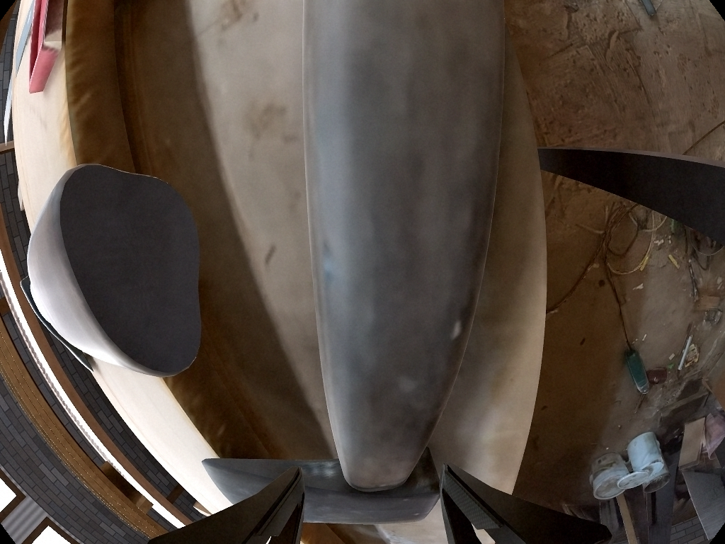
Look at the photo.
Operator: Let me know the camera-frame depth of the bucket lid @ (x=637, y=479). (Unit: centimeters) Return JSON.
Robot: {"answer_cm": 82.2}
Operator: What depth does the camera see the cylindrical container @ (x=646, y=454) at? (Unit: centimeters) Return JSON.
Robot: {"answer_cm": 84.7}
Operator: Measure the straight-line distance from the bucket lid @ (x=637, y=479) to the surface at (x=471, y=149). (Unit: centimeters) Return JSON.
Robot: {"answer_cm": 191.3}
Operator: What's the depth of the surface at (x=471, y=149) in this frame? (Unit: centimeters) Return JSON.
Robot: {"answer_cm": 6.2}
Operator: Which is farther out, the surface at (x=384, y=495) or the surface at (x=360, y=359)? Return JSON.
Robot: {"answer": "surface at (x=384, y=495)"}
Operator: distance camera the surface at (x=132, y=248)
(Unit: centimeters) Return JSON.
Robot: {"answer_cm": 5.6}
